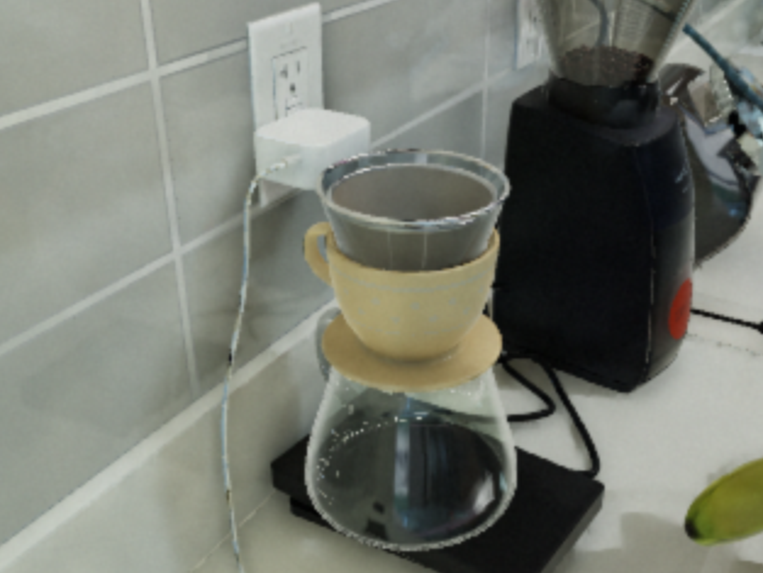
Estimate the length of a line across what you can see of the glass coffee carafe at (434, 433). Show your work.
Real span: about 12.4 cm
Edge pixels: (314, 425), (511, 439)
Apparent span = sqrt((511 - 314)^2 + (439 - 425)^2) = 197 px
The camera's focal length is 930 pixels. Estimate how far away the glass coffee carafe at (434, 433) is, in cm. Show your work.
Distance = focal length * real span / apparent span = 930 * 12.4 / 197 = 58.5 cm
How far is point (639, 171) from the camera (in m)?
0.695
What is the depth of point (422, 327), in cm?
51.7
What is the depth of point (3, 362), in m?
0.439
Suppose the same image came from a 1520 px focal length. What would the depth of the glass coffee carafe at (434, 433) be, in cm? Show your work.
Distance = focal length * real span / apparent span = 1520 * 12.4 / 197 = 95.7 cm
